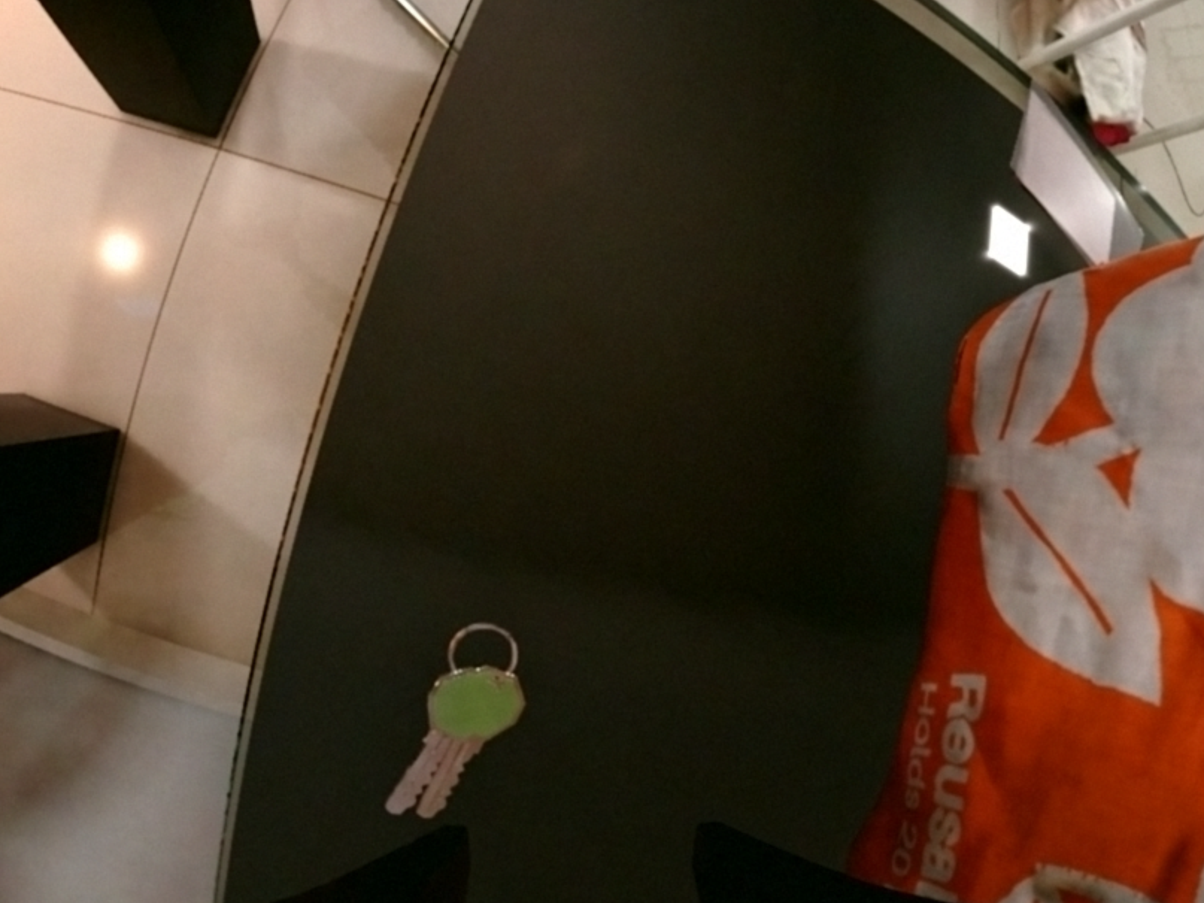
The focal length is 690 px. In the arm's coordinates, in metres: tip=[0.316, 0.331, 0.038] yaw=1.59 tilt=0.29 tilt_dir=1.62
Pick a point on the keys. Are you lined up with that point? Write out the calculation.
Keys: at (482, 696)
Spot straight below the gripper: (490, 673)
Error right in the image ~ -0.002 m
Error up in the image ~ -0.008 m
Image right, in the arm's axes = (cos(yaw), sin(yaw)) = (cos(1.59), sin(1.59)) = (-0.019, 1.000)
Image up, in the arm's axes = (-sin(yaw), cos(yaw)) = (-1.000, -0.019)
Move = error right * image right + error up * image up = -0.002 * (-0.019, 1.000) + (-0.008) * (-1.000, -0.019) = (0.008, -0.002) m
Target = tip + move = (0.316, 0.331) + (0.008, -0.002) = (0.324, 0.329) m
Distance to move = sqrt(0.008**2 + (-0.002)**2) = 0.008 m
Lined up (within 0.02 m)? 0.008 < 0.02, so yes
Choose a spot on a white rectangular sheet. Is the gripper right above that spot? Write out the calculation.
White rectangular sheet: at (1061, 151)
Spot straight below the gripper: (490, 673)
Error right in the image ~ 0.280 m
Error up in the image ~ 0.198 m
Image right, in the arm's axes = (cos(yaw), sin(yaw)) = (cos(1.59), sin(1.59)) = (-0.019, 1.000)
Image up, in the arm's axes = (-sin(yaw), cos(yaw)) = (-1.000, -0.019)
Move = error right * image right + error up * image up = 0.280 * (-0.019, 1.000) + 0.198 * (-1.000, -0.019) = (-0.203, 0.276) m
Target = tip + move = (0.316, 0.331) + (-0.203, 0.276) = (0.113, 0.607) m
Distance to move = sqrt((-0.203)**2 + 0.276**2) = 0.343 m
Lined up (within 0.02 m)? 0.343 >= 0.02, so no
